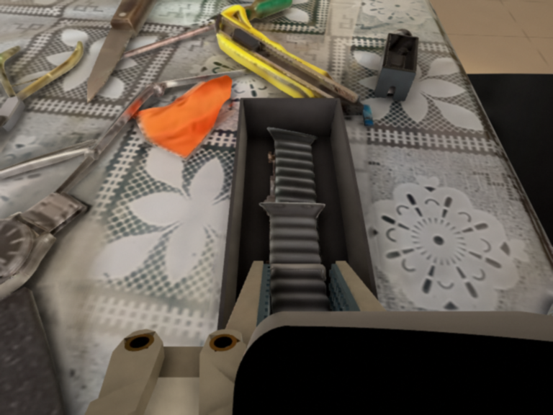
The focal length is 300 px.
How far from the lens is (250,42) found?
9.77 inches

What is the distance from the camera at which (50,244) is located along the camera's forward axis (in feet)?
0.52

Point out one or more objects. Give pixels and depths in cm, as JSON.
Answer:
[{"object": "wooden handled knife", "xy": [124, 26], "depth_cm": 27.7}, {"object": "silver watch", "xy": [19, 259], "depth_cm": 14.4}, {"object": "orange cloth", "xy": [179, 134], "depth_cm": 20.9}, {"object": "yellow utility knife", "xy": [318, 86], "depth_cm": 22.8}, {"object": "ribbed watch strap", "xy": [297, 264], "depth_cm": 13.3}, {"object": "nippers", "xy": [12, 104], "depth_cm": 22.3}]

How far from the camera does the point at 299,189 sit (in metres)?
0.17

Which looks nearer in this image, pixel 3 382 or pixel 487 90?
pixel 3 382

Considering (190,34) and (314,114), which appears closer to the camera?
(314,114)

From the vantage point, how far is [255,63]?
241 millimetres

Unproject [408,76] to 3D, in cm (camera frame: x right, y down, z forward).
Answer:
(9.4, -9.3, 21.6)

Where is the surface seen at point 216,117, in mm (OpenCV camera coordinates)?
(-43, -64, 215)

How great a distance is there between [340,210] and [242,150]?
68 millimetres

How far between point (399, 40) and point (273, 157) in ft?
0.50

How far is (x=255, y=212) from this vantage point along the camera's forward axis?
17.5 centimetres

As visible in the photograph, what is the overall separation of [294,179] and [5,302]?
0.15 meters

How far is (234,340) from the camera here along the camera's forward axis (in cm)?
6.7

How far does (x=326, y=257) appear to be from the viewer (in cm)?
15.9

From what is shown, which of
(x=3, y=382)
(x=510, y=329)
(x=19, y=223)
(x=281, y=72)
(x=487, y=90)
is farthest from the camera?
(x=487, y=90)

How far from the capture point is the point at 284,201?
167 millimetres

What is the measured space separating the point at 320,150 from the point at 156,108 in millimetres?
120
